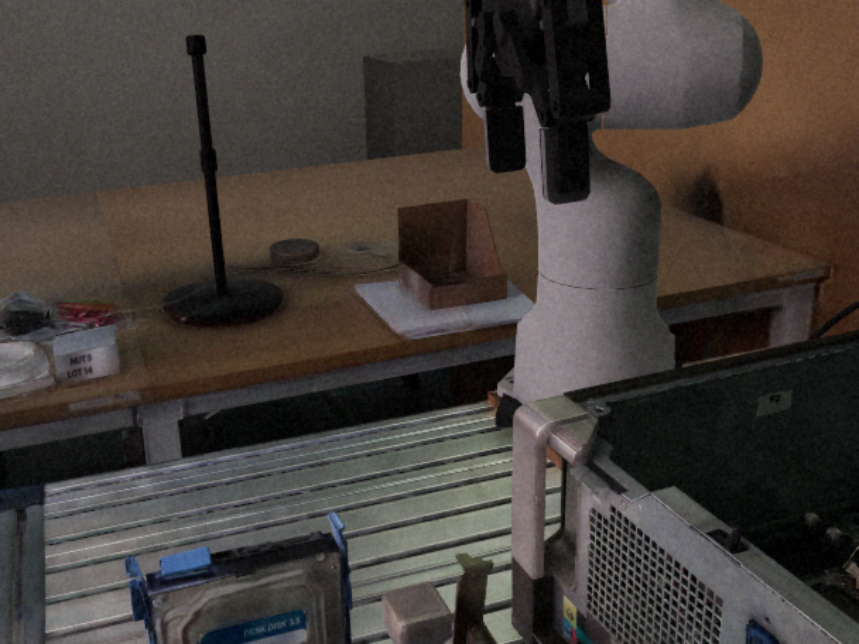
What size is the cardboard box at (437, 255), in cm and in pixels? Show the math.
Real size ≈ 16.1 cm
Edges: (398, 261), (495, 248)
Apparent size = sqrt((495 - 398)^2 + (261 - 248)^2) = 98 px
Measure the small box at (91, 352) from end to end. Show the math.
Real size ≈ 8.9 cm
Edges: (55, 360), (119, 347)
Apparent size = sqrt((119 - 55)^2 + (360 - 347)^2) = 65 px
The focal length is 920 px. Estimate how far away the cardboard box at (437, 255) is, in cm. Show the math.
Distance from the camera = focal length * real size / apparent size = 920 * 16.1 / 98 = 151.1 cm
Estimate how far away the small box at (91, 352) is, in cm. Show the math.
Distance from the camera = focal length * real size / apparent size = 920 * 8.9 / 65 = 126.0 cm
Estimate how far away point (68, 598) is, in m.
0.72
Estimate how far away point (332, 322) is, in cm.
142.1
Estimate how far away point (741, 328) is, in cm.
178.4
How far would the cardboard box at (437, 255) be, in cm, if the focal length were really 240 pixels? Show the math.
Distance from the camera = focal length * real size / apparent size = 240 * 16.1 / 98 = 39.4 cm
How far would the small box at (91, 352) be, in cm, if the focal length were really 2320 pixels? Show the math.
Distance from the camera = focal length * real size / apparent size = 2320 * 8.9 / 65 = 317.7 cm
